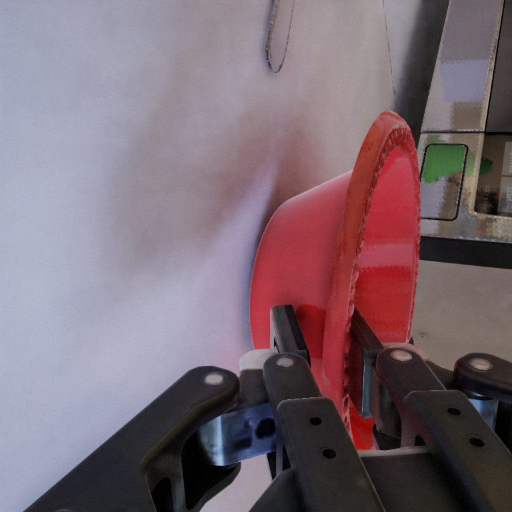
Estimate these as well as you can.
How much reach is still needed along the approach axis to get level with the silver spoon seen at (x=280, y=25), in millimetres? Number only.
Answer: 51
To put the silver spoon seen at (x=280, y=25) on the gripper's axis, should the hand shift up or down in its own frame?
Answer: up
